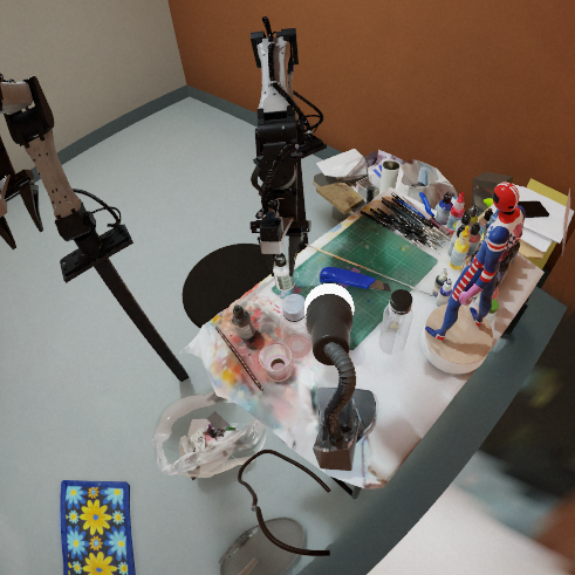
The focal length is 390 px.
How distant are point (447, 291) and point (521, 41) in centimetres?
102.7

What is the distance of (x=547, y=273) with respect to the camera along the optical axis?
146.7cm

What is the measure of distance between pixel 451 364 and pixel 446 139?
1264mm

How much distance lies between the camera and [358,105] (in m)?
1.798

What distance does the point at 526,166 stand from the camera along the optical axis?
1271mm

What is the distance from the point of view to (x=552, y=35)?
0.862m

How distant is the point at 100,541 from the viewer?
109.1 centimetres

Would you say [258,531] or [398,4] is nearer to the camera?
[258,531]

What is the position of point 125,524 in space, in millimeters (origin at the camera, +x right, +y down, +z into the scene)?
(-598, 848, 1135)

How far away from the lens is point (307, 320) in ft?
1.553

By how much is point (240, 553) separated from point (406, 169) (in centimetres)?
157.3

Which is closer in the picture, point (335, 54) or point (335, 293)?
point (335, 293)

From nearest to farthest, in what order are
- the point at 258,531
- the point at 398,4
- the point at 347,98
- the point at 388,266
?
1. the point at 388,266
2. the point at 258,531
3. the point at 398,4
4. the point at 347,98

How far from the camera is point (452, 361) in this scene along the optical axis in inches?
24.04

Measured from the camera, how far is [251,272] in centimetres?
124.8

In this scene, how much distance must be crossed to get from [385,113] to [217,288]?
3.905 ft

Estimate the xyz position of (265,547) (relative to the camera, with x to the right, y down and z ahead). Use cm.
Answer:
(-8.9, 85.0, 106.9)
